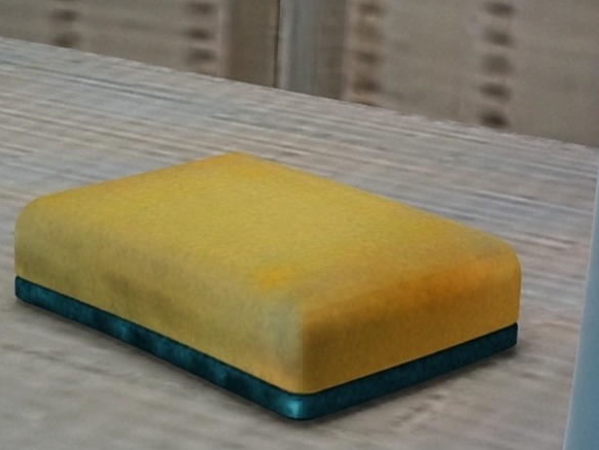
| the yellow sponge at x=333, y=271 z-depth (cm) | 42.6 |
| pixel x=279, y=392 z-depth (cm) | 41.8 |
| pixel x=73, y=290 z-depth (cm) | 46.4 |
